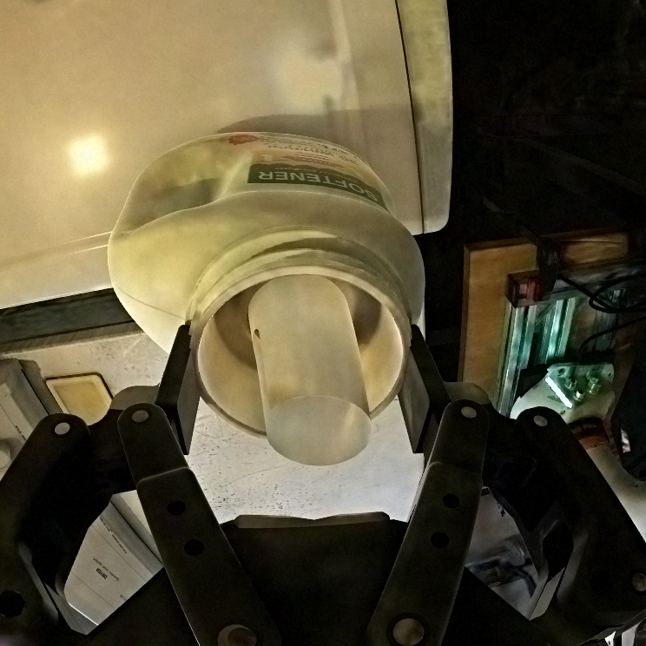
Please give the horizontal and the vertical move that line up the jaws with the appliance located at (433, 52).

Roughly 10.7 cm to the right and 10.3 cm up.

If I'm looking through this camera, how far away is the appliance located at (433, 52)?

Roughly 26.9 cm.

